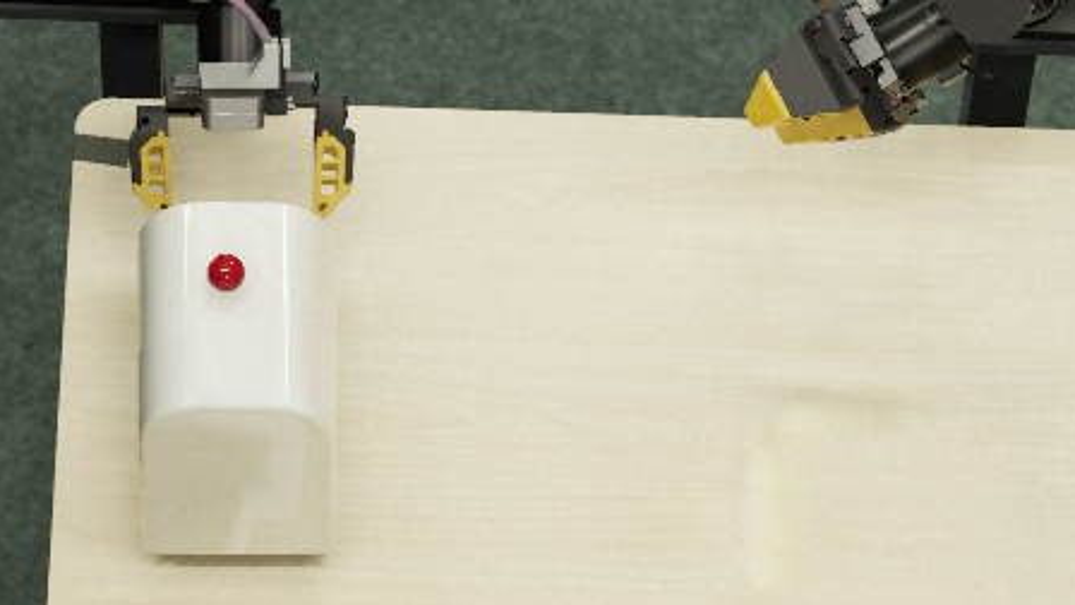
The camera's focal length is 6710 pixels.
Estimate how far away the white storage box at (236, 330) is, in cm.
458.1
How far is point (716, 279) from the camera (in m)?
4.615
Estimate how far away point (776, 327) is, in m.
4.599
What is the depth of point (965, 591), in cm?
450.9
